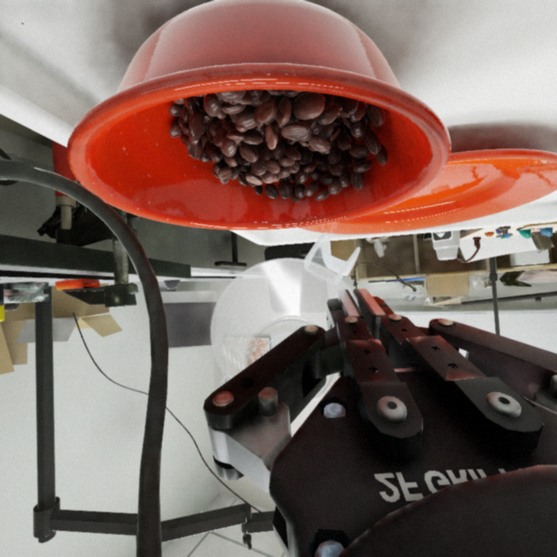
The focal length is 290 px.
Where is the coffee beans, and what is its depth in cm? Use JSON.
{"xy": [223, 138], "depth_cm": 13.5}
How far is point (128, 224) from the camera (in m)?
0.352
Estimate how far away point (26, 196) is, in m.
1.468
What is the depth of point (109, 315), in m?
1.249
